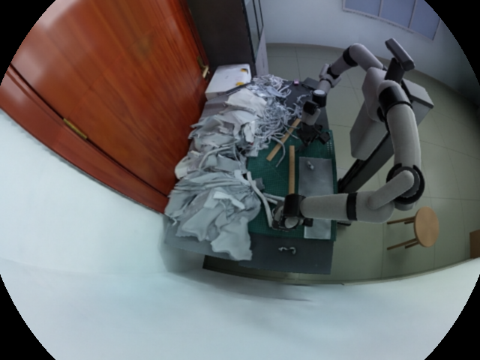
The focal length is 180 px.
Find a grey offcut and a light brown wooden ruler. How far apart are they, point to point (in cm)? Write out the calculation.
Grey offcut: pixel (222, 164), depth ≈ 86.7 cm
Light brown wooden ruler: pixel (292, 175), depth ≈ 81.8 cm
Gap across the image ≈ 33.8 cm
Depth gap = 86.7 - 81.8 = 4.9 cm
Straight-line distance = √(gap across the image² + depth gap²) = √(33.8² + 4.9²) = 34.2 cm
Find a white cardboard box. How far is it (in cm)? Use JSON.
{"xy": [229, 75], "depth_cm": 106.5}
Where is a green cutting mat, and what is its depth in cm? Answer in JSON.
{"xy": [280, 183], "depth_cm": 81.8}
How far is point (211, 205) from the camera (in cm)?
74.7
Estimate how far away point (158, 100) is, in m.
0.708
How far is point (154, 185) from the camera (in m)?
0.771
